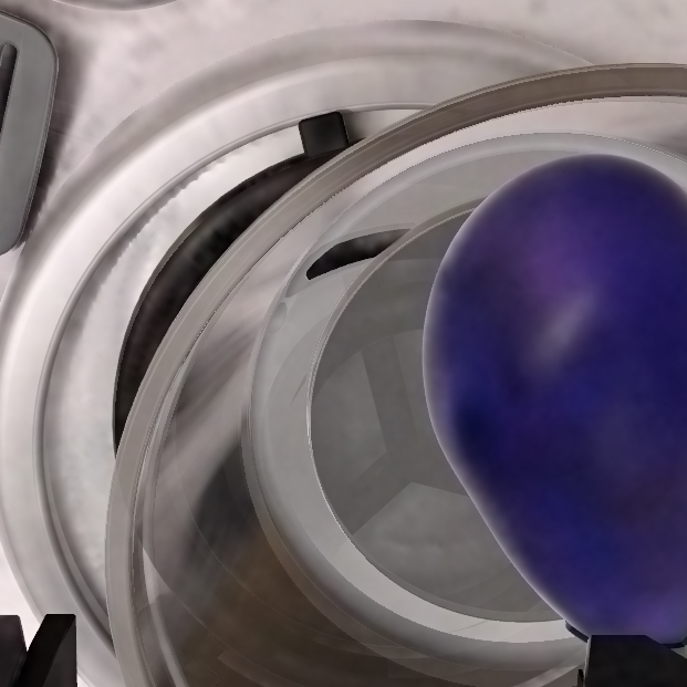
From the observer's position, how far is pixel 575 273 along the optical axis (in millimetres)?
126

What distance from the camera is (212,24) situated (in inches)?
6.91

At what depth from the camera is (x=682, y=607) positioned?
0.499 ft

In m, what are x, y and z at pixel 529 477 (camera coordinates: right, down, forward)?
(0.021, 0.015, 0.135)

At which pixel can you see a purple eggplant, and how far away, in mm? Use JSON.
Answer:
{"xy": [636, 314], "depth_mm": 126}

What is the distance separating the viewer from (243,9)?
175 millimetres

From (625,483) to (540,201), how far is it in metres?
0.03

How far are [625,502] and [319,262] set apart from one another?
0.06m

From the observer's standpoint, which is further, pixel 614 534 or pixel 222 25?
pixel 222 25

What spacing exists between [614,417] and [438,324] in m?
0.02

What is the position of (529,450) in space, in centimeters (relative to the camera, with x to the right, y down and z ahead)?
(2.1, 1.2, 13.3)

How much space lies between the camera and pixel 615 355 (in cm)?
12.6

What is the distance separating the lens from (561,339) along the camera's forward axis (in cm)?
12.7

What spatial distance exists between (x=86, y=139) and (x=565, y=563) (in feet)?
0.31

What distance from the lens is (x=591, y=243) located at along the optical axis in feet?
0.41

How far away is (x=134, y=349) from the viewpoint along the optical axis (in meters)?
0.17

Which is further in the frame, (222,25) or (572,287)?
(222,25)
